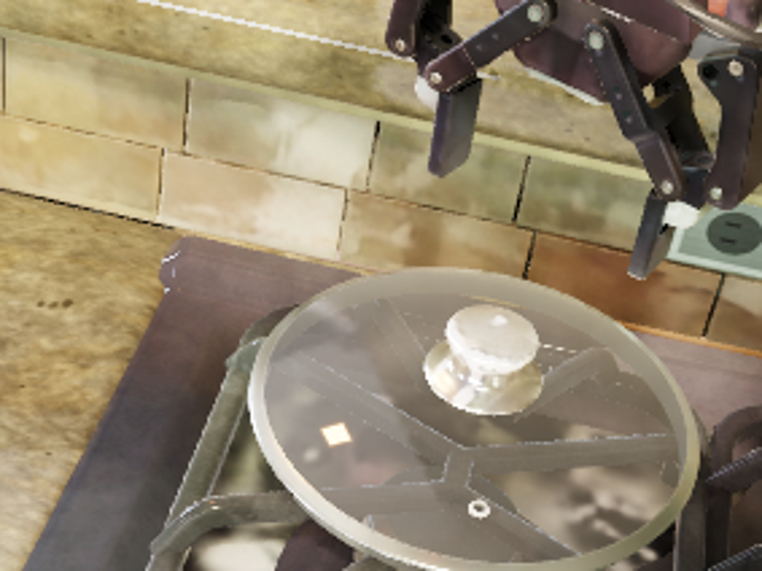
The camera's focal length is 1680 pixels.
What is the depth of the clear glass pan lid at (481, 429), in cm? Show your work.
True size ≈ 19.2 cm
Opposite edges: (250, 372), (694, 483)
Apparent size = sqrt((694 - 250)^2 + (483 - 372)^2) = 458 px
Distance from the camera = focal length * true size / apparent size = 1680 * 19.2 / 458 = 70.4 cm
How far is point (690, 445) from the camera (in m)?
0.715
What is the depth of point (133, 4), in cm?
77.9
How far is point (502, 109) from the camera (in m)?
0.778
